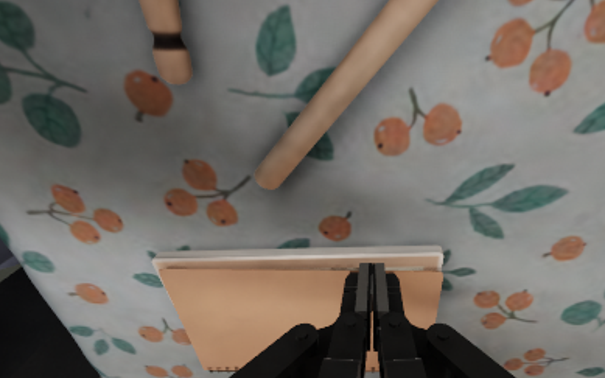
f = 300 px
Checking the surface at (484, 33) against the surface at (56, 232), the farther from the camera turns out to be the surface at (56, 232).
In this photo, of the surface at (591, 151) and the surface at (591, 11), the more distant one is the surface at (591, 151).
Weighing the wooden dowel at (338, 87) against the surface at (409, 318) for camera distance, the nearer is the wooden dowel at (338, 87).
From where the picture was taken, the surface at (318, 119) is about 15.1 centimetres away.
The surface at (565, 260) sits 17.9 centimetres from the camera.
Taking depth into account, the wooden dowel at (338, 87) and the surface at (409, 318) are 18.8 centimetres apart.
